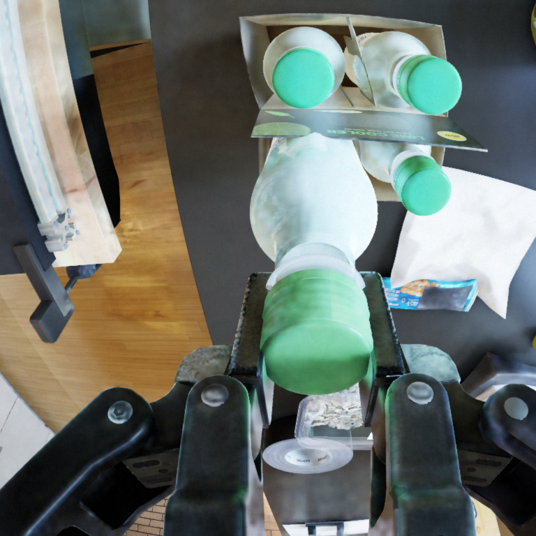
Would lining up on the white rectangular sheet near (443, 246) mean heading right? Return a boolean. true
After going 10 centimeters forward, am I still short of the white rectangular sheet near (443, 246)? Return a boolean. true
